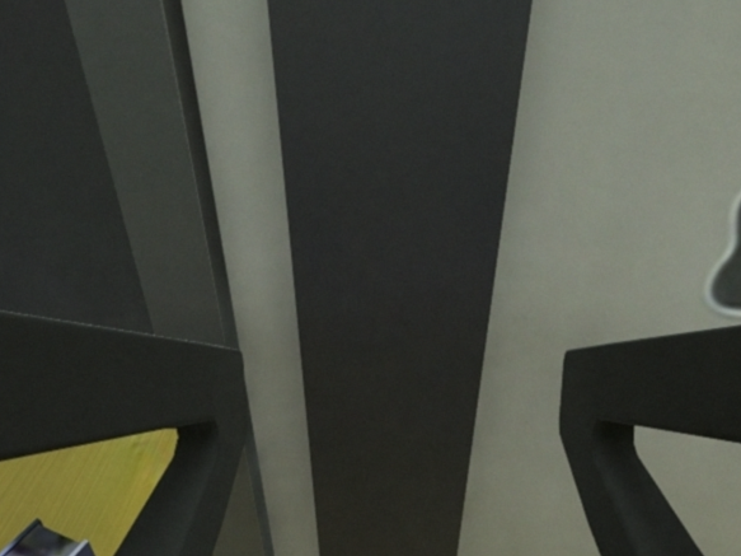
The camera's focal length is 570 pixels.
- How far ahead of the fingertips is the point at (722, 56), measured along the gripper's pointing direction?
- Around 2.0 centimeters.
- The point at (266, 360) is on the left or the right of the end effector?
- Left.
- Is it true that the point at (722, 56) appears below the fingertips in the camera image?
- No.
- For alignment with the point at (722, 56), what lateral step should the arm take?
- Right 5.6 centimeters.
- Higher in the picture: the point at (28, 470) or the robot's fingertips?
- The robot's fingertips.
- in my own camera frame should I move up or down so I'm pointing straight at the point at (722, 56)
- Up.
